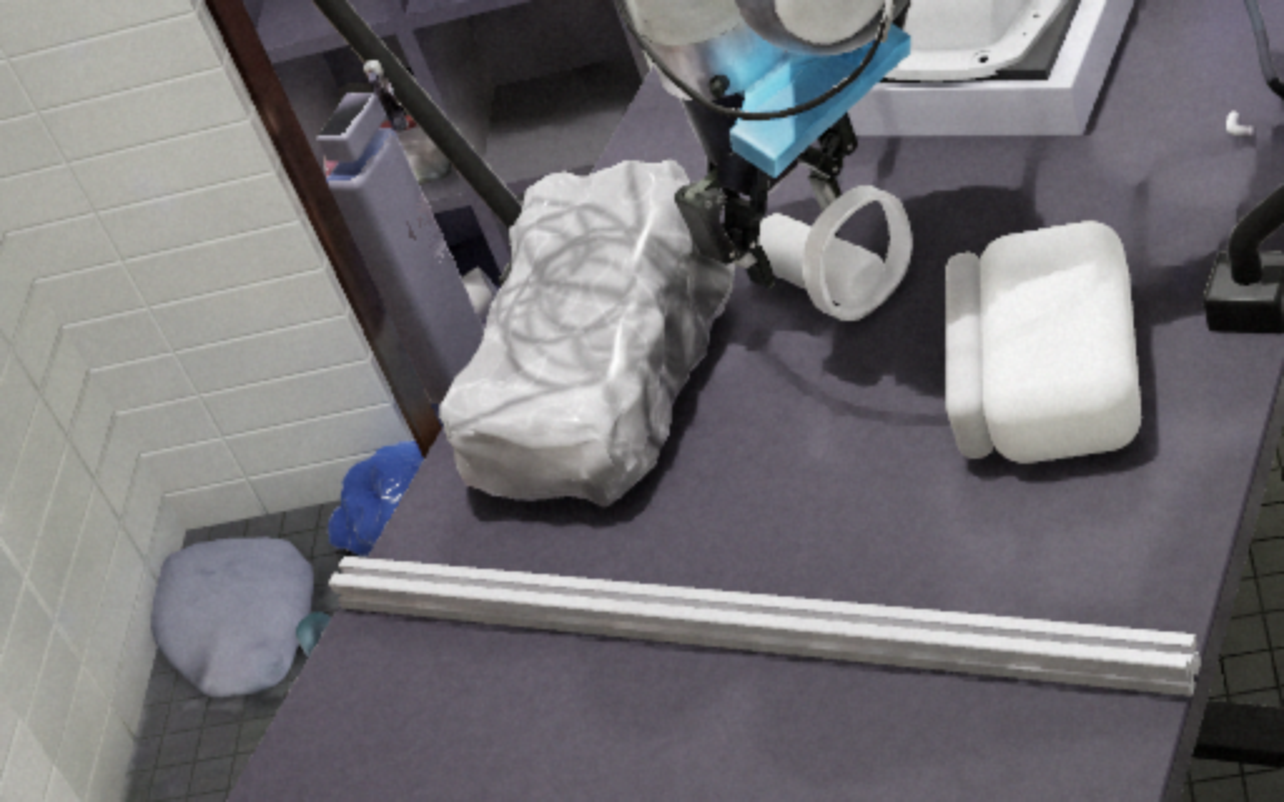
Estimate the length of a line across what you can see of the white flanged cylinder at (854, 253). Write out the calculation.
True size ~ 9.7 cm
Edge pixels: (782, 278), (910, 235)
Size in the image = sqrt((910 - 782)**2 + (278 - 235)**2) = 135 px
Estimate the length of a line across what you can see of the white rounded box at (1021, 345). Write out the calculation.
True size ~ 11.8 cm
Edge pixels: (945, 352), (1133, 335)
Size in the image = sqrt((1133 - 945)**2 + (352 - 335)**2) = 189 px
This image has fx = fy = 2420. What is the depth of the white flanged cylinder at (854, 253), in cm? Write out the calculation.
Distance = focal length * true size / size in the image = 2420 * 9.7 / 135 = 173.9 cm
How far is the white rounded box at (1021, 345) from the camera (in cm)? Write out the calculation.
Distance = focal length * true size / size in the image = 2420 * 11.8 / 189 = 151.1 cm
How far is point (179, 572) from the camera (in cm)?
303.5
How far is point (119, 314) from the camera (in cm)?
291.2
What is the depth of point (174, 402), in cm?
300.5
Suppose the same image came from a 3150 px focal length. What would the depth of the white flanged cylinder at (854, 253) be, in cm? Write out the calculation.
Distance = focal length * true size / size in the image = 3150 * 9.7 / 135 = 226.3 cm
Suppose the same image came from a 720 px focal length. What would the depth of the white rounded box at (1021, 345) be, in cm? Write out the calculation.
Distance = focal length * true size / size in the image = 720 * 11.8 / 189 = 45.0 cm
